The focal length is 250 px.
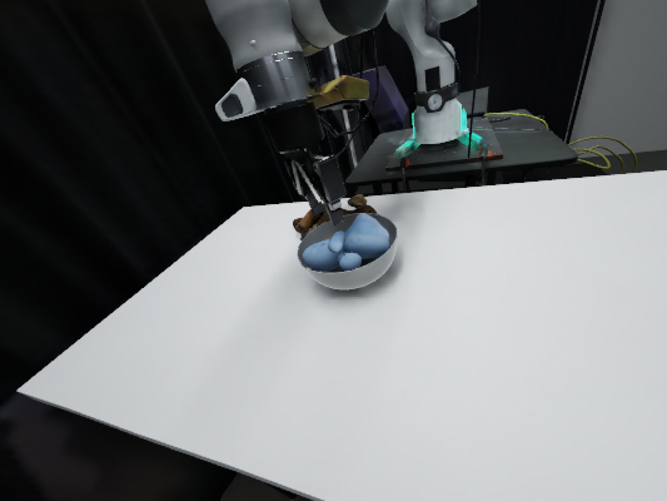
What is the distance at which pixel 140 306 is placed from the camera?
563mm

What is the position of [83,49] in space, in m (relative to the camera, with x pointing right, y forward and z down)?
(-0.604, 0.694, -0.493)

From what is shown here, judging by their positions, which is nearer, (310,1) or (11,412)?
(310,1)

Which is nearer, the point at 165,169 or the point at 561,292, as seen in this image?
the point at 561,292

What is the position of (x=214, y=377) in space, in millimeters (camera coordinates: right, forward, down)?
(-156, 362, 172)

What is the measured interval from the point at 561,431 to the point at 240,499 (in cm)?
132.7

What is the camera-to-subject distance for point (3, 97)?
0.602m

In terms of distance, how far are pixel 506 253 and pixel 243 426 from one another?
0.432 meters

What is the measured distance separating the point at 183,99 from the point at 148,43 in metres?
0.148

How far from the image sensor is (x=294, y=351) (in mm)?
356

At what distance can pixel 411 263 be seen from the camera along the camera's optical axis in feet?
1.396

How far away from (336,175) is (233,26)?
18.7 centimetres

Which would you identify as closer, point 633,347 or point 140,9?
point 633,347

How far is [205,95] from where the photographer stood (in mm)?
997

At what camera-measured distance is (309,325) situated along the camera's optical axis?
385mm

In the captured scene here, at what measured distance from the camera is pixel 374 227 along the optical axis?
1.349ft

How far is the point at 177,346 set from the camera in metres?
0.434
